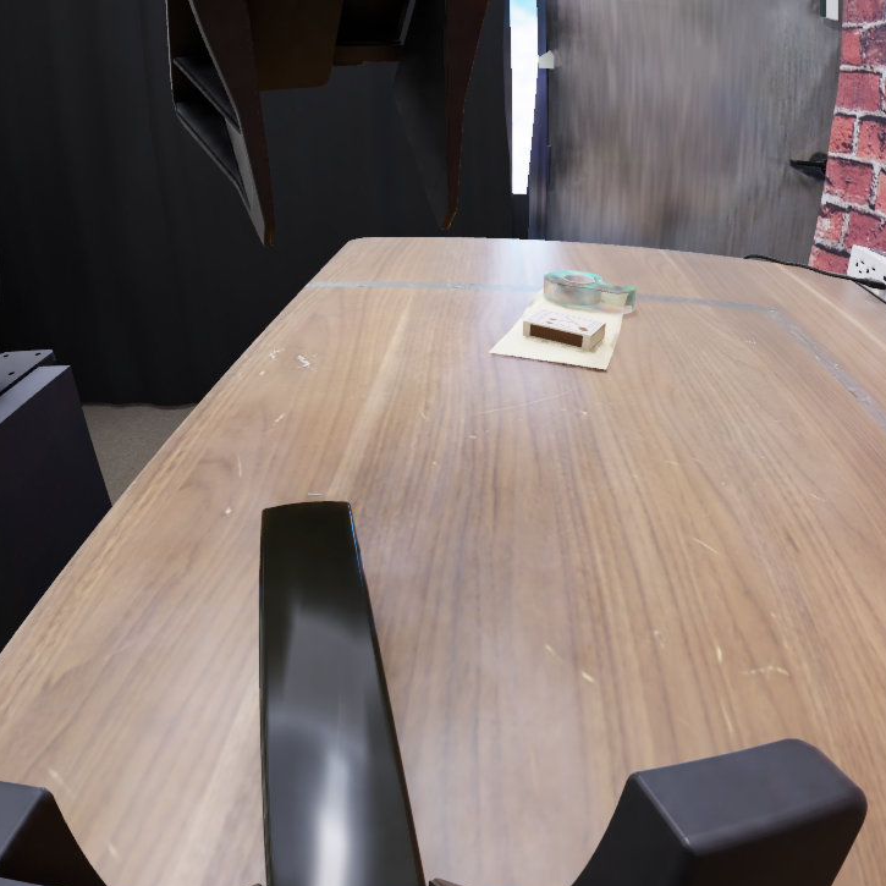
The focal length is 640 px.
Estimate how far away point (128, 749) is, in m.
0.188
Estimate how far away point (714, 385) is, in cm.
38.7
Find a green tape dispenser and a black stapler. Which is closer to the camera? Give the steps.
Green tape dispenser: at (620, 302), depth ≈ 49.1 cm
Black stapler: at (312, 659), depth ≈ 14.4 cm
Compare the depths: 14.4 < 49.1
Closer to the camera: black stapler
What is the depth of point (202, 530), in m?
0.288
